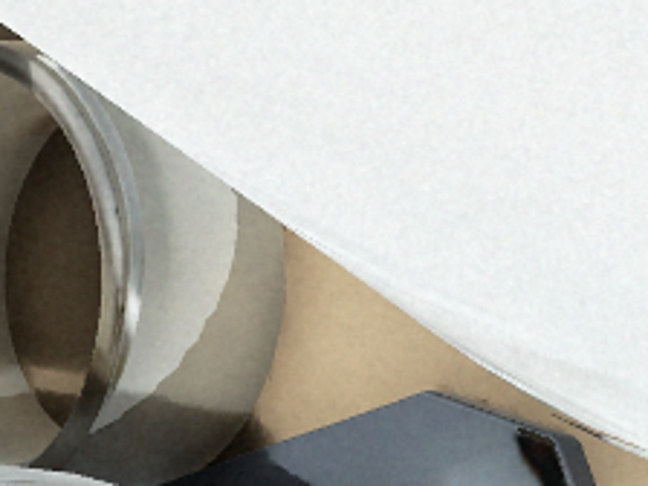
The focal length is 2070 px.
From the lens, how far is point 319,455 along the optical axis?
0.180 m

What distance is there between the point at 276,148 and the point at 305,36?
18 millimetres

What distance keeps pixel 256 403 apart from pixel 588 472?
37 millimetres

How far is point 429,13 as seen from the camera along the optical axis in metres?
0.093

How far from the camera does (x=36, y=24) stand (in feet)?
0.363

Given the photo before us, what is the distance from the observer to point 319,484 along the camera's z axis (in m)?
0.180

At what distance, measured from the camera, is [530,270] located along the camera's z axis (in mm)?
120

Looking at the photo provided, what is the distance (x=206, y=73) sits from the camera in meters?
0.105

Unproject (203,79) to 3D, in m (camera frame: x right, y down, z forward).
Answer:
(-0.006, -0.008, 0.106)

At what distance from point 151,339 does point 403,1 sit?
0.284 feet

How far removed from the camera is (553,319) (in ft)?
0.424

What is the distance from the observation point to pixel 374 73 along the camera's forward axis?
99 millimetres

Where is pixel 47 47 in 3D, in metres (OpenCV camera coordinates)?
(-0.016, -0.011, 0.118)

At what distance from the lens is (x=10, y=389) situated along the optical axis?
0.679 feet

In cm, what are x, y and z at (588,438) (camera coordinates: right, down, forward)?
(2.1, 1.6, 16.6)
